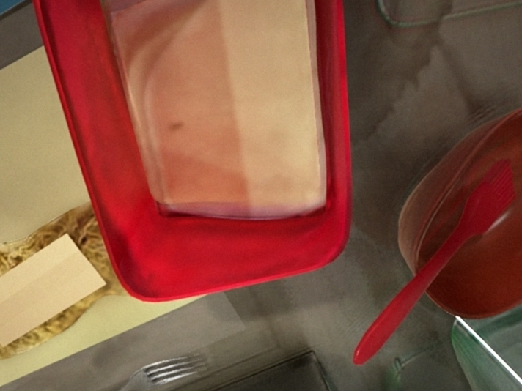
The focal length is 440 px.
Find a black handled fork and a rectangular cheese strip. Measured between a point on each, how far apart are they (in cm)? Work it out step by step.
Black handled fork: pixel (146, 381), depth ~ 39.0 cm
Rectangular cheese strip: pixel (13, 309), depth ~ 33.9 cm
Difference across the image ~ 11.9 cm
Depth difference = 39.0 - 33.9 = 5.1 cm
Total distance = sqrt(difference across the image**2 + depth difference**2) = sqrt(11.9**2 + 5.1**2) = 12.9 cm
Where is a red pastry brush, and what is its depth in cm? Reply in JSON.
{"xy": [486, 192], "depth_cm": 30.3}
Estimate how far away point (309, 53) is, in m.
0.20
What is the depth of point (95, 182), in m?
0.20
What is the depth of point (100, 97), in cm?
22.5
